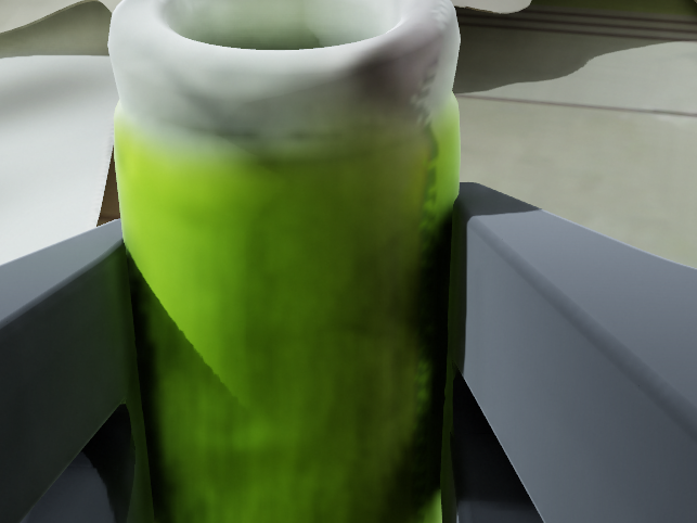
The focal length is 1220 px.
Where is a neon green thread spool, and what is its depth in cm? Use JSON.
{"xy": [323, 74], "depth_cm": 6.3}
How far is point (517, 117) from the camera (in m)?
0.264
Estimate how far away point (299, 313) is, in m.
0.069
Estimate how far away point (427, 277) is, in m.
0.073
